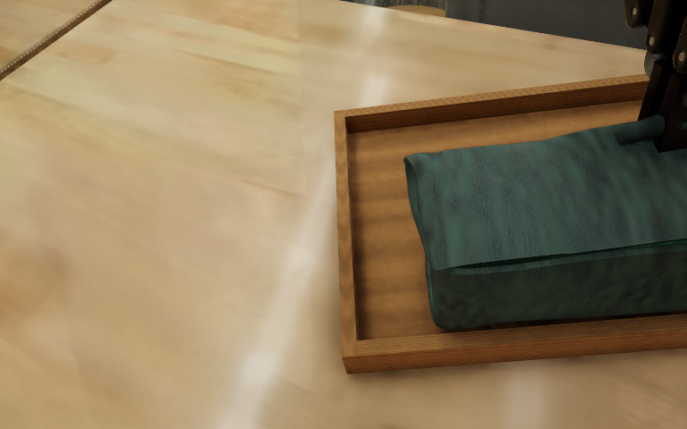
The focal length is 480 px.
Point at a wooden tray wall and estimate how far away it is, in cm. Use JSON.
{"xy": [657, 330], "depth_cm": 23.2}
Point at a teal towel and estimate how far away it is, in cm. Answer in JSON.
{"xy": [589, 189], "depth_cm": 20.3}
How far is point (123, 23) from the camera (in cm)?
53.4
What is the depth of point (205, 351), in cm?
28.2
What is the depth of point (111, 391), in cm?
27.4
